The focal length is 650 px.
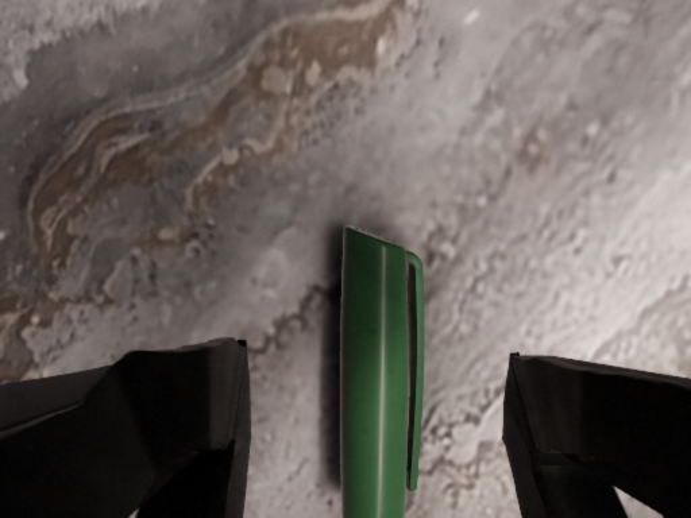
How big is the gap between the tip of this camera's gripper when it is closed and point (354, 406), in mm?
35

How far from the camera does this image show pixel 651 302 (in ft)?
0.425

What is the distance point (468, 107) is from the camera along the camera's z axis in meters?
0.123

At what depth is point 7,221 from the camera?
0.128 m

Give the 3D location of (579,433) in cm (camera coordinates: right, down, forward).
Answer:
(2.2, 1.6, 6.1)

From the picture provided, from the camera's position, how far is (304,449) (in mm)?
137

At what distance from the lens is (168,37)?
0.397 feet

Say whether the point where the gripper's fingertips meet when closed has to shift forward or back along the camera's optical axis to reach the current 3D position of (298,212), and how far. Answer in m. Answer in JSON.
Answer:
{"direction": "forward", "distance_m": 0.040}

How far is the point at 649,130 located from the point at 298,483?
100mm

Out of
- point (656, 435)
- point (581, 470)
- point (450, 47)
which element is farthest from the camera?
point (450, 47)

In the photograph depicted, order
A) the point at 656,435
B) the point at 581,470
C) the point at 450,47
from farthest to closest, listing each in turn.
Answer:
the point at 450,47 → the point at 581,470 → the point at 656,435

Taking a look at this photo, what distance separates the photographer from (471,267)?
5.07 inches

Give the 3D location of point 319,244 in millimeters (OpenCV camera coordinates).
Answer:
(-5, -3, 128)

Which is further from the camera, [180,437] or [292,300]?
[292,300]

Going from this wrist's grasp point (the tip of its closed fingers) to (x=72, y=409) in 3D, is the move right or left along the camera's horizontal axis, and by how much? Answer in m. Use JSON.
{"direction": "left", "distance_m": 0.020}

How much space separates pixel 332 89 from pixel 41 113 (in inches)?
2.19

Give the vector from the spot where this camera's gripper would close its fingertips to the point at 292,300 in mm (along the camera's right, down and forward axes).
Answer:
(-15, -10, 43)

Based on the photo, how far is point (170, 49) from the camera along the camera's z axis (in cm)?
12.1

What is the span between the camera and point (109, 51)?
0.122 metres

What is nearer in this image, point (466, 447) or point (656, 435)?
point (656, 435)

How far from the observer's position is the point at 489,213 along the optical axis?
0.415ft

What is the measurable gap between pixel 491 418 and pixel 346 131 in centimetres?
6.6

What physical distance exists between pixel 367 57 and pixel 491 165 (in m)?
0.031

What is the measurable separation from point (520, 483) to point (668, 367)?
0.216 ft

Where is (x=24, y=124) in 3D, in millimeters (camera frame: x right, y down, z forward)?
(-61, -26, 125)

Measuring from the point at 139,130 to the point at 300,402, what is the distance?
63 millimetres
